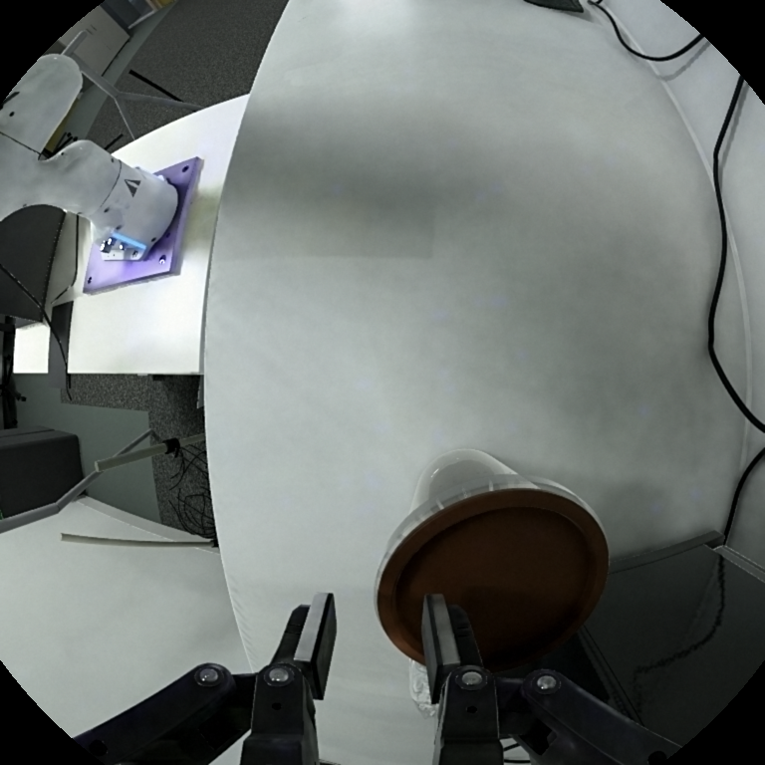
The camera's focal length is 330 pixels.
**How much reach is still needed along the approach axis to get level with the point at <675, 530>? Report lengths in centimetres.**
10.9 cm.

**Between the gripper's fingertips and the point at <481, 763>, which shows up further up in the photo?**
The gripper's fingertips.

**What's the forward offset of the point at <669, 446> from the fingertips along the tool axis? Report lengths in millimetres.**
114 mm.

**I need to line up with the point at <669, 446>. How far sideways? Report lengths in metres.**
0.267 m right.

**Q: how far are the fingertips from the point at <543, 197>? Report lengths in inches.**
12.1 in.

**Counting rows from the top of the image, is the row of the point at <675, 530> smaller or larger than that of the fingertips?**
Smaller.

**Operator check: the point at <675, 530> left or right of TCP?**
Right.

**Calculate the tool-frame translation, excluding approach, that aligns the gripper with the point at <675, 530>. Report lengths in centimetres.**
30.0 cm right; 6.9 cm down.

